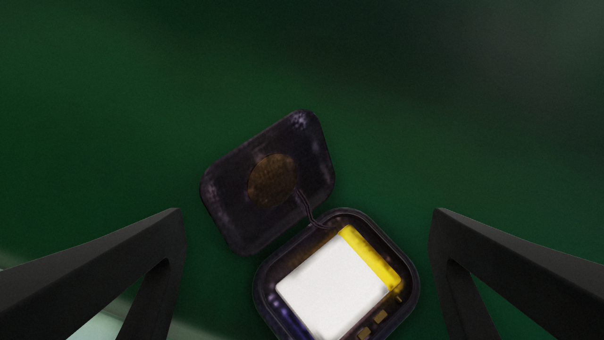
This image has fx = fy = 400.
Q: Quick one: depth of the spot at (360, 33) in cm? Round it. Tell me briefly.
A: Estimated at 19 cm.
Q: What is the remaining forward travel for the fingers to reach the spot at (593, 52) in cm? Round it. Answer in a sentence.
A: The spot at (593, 52) is 11 cm ahead.
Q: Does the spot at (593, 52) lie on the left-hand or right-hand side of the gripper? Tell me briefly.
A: Right, judging by the image.
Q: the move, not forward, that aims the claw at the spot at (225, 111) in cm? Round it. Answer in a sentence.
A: Move the gripper 3 cm left and 1 cm up.
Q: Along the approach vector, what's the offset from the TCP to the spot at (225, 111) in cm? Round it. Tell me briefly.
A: Approx. 7 cm.
